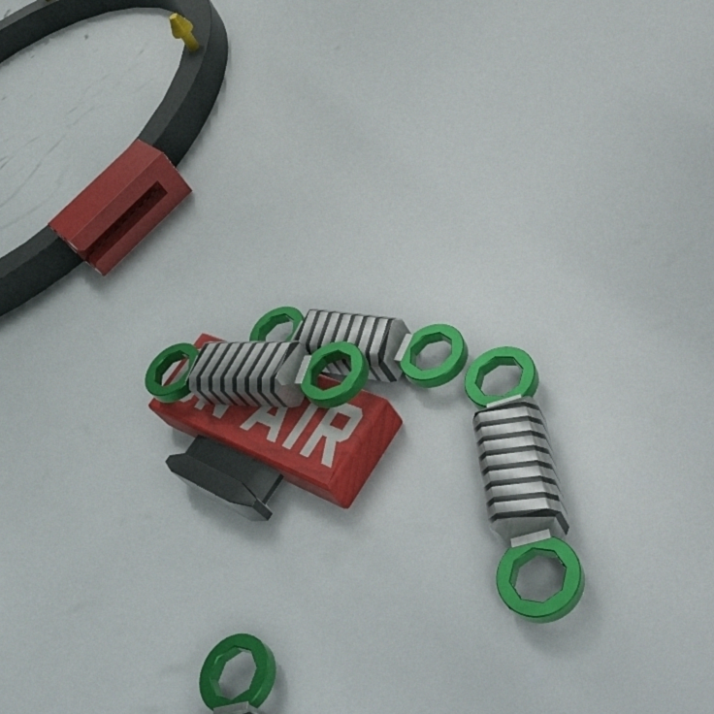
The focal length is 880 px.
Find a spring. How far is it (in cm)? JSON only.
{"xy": [531, 531], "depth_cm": 18.6}
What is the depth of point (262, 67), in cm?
36.3
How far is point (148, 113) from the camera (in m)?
0.380
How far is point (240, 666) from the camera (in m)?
0.207
